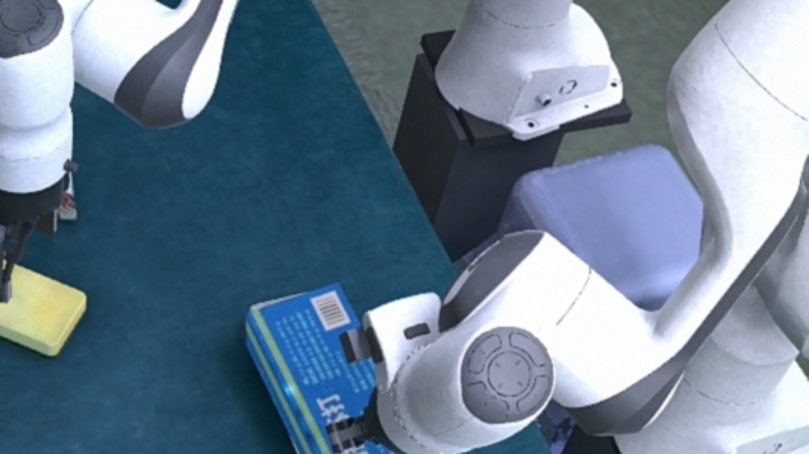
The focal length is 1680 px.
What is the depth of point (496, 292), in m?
1.246
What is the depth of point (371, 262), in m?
1.786
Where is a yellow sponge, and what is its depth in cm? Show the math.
Position in the image: (37, 318)
Edge pixels: (6, 341), (35, 272)
Size in the image = √((35 - 6)² + (341 - 272)²) = 75 px
Physical size ≈ 7.7 cm
Depth = focal length · physical size / size in the image = 1680 · 7.7 / 75 = 172.5 cm
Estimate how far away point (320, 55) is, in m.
1.971
